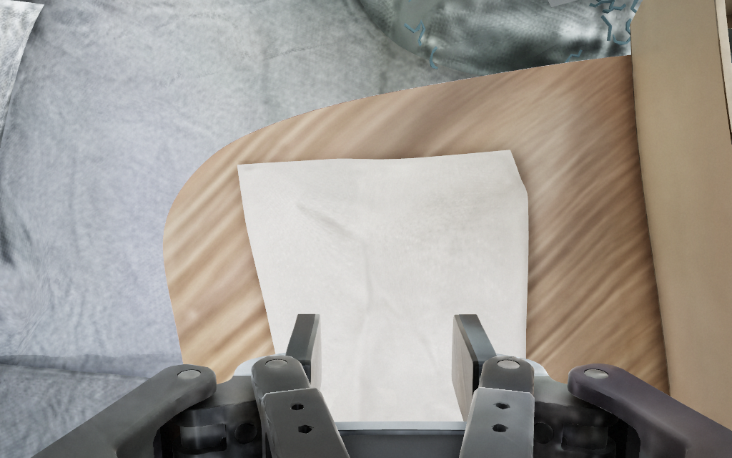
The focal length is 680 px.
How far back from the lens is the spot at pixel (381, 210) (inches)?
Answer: Maybe 12.9 in.
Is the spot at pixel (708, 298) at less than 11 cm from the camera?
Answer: No.
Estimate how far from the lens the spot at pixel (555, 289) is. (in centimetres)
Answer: Depth: 32.2 cm.
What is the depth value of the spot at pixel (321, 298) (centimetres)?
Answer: Roughly 31.9 cm.
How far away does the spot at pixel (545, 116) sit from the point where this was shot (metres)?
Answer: Estimated at 0.341 m.
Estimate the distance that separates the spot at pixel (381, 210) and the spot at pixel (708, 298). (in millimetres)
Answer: I'd say 145 mm.
